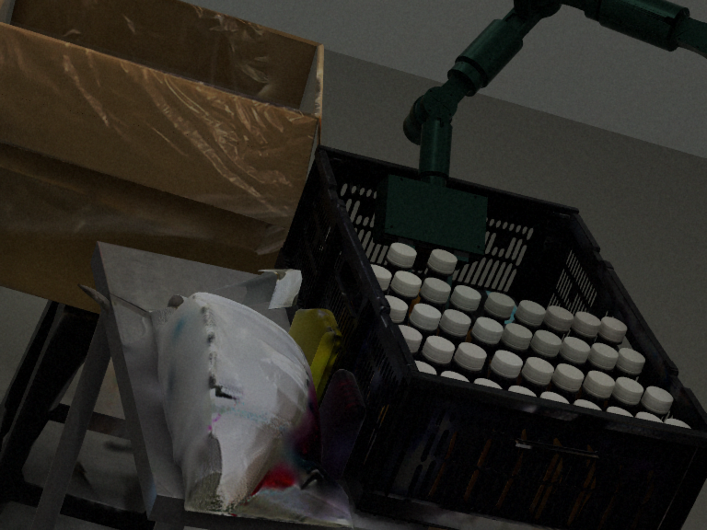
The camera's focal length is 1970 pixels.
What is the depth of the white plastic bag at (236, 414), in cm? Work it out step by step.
Actual size ≈ 18.0 cm
Opposite edges: (168, 429), (316, 397)
Size in the image = √((316 - 168)² + (429 - 397)²) = 151 px
Depth = focal length × actual size / size in the image = 1970 × 18.0 / 151 = 234.8 cm
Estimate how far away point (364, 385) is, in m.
2.454
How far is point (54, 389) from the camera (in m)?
3.464
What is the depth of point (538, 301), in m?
2.940
